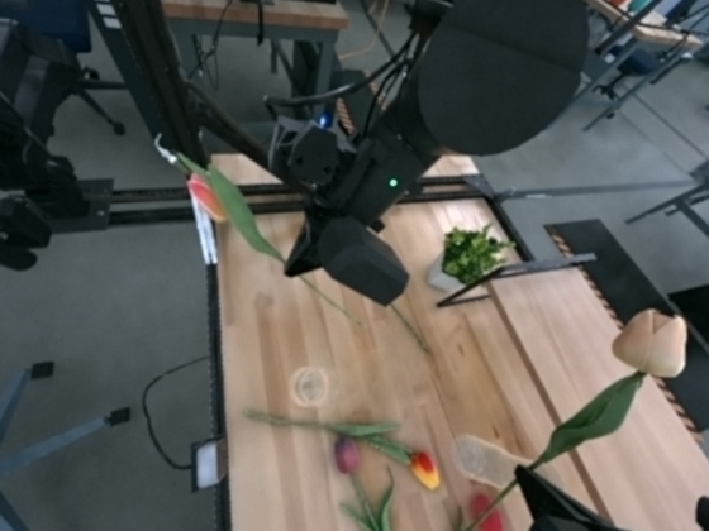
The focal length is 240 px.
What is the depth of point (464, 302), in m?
0.529
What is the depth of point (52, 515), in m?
0.834
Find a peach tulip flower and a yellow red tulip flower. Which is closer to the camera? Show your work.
Peach tulip flower: at (652, 336), depth ≈ 16.9 cm
Yellow red tulip flower: at (431, 481), depth ≈ 36.1 cm
Comparison: 16.9 < 36.1
Answer: peach tulip flower
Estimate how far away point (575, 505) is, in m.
0.186
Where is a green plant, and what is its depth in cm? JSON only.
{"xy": [458, 248], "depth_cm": 45.6}
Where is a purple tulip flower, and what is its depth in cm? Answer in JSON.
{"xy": [343, 460], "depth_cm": 34.6}
